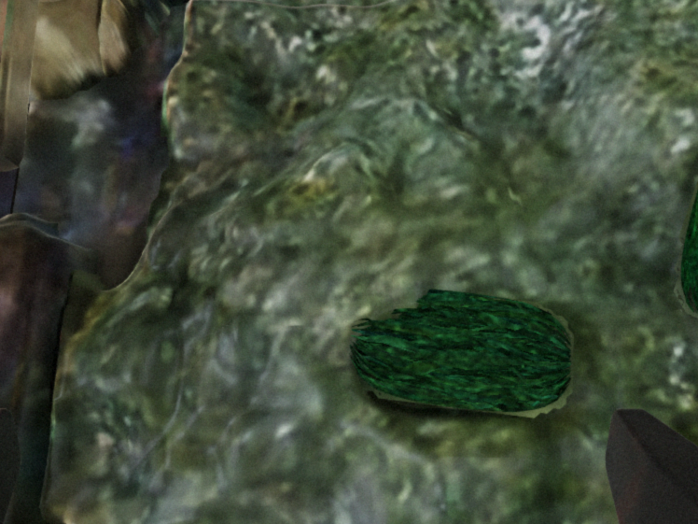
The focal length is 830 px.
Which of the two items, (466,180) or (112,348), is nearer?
(112,348)

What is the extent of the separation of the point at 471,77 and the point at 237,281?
21.4 centimetres

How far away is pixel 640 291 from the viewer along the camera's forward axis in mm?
461

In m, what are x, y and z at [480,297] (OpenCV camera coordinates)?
(0.066, 0.018, 0.419)

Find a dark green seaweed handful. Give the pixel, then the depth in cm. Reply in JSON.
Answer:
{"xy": [519, 353], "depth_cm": 40.4}

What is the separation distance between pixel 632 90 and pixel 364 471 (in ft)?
0.862

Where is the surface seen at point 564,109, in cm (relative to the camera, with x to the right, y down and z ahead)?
(13.0, -9.2, 49.9)

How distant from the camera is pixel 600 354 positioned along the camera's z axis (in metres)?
0.442

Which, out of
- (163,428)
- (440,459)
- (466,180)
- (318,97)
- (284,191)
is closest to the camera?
(440,459)

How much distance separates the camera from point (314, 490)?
1.316ft

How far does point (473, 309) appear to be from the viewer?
1.358 feet

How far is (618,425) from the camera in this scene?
4.57 inches

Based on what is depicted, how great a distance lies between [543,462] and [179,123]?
0.910 feet

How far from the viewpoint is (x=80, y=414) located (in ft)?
1.332

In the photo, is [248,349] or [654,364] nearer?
[248,349]

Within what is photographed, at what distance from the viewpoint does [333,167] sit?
43.9cm

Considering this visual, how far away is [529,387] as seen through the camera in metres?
0.397

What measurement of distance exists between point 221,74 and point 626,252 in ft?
0.855
